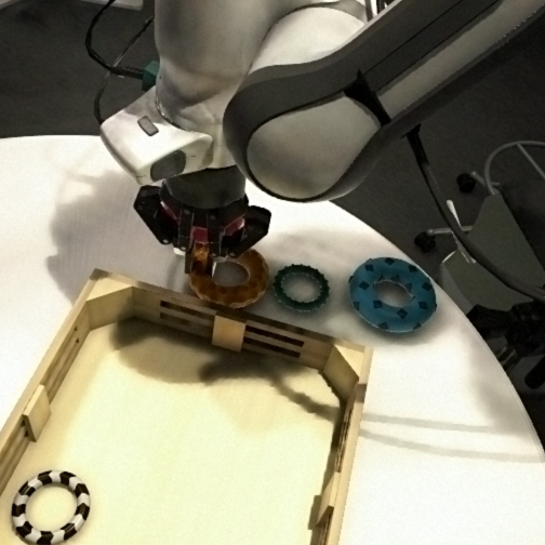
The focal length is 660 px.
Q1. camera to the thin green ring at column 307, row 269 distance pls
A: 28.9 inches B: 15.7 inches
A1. A

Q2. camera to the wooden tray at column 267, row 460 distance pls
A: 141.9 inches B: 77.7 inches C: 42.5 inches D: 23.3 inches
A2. D

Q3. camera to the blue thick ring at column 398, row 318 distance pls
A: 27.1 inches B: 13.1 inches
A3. A

